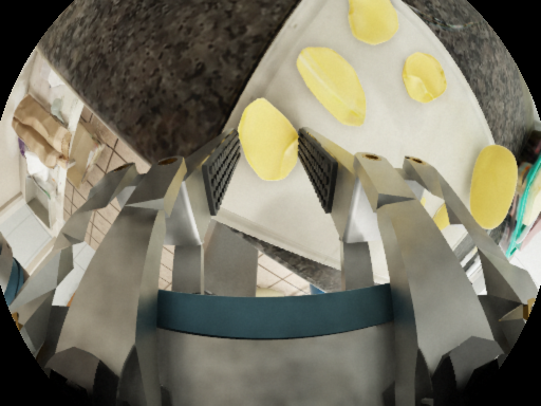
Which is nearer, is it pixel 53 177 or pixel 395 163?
pixel 395 163

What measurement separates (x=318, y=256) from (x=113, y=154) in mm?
1488

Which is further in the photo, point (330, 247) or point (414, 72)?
point (330, 247)

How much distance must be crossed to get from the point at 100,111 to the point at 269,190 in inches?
7.37

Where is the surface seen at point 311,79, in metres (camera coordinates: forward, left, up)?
(0.114, -0.028, 0.085)

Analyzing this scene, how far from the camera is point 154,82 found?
11.9 centimetres

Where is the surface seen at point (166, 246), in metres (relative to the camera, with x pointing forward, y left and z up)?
(1.437, 0.868, -0.366)

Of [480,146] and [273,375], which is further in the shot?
[480,146]

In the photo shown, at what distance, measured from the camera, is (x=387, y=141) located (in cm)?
13.7

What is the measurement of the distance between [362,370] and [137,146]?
198mm

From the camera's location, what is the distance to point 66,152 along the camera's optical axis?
412 millimetres

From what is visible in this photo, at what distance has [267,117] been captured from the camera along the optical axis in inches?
4.56

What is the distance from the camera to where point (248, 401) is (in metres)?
0.010

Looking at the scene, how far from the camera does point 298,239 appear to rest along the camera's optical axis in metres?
0.186

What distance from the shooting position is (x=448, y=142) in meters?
0.131

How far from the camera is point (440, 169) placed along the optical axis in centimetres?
14.7

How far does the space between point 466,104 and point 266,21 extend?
0.685ft

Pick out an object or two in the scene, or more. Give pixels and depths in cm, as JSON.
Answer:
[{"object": "brown paper bag", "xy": [60, 144], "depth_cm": 38.1}, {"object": "potato slice", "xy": [276, 151], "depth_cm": 12.8}, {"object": "peeled yellow potato", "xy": [489, 188], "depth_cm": 11.0}]
